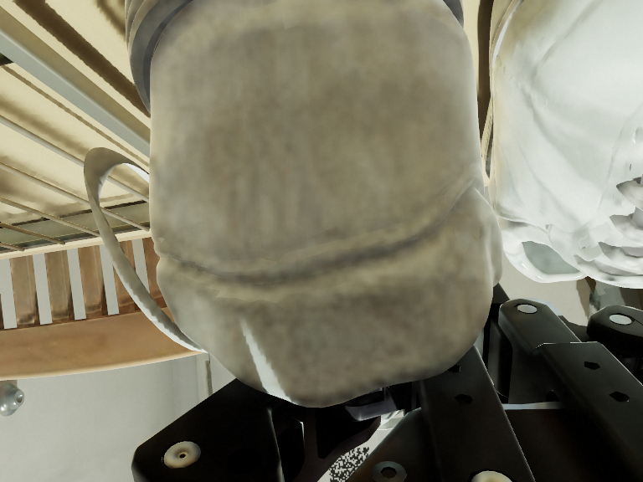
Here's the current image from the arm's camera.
d(the metal shoe rack @ (84, 97), point (452, 53)) = 13.9 cm.
sensor-to-metal shoe rack @ (84, 97) distance = 18.3 cm.
point (6, 317) range from camera = 107.1 cm.
point (537, 313) ↔ point (204, 141) distance = 8.2 cm.
greater camera distance (point (204, 141), point (84, 401)) = Point (84, 401).
spatial distance point (59, 3) to point (84, 401) = 132.4 cm.
estimated depth of point (537, 313) = 11.8 cm.
closer: point (452, 53) or point (59, 3) = Point (452, 53).
